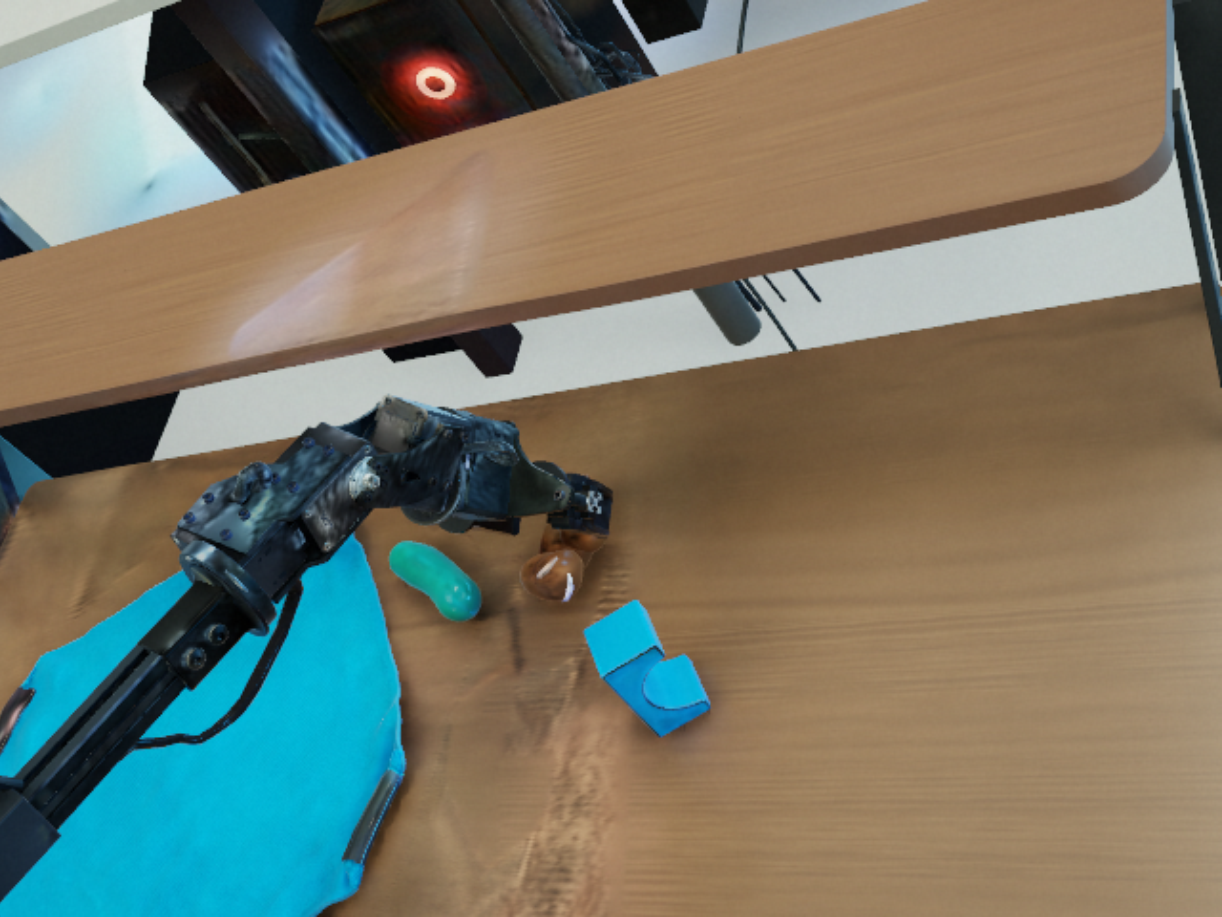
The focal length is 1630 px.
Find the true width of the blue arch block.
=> About 3.0cm
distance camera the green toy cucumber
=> About 88.2cm
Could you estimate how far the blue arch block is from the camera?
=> About 73.7cm
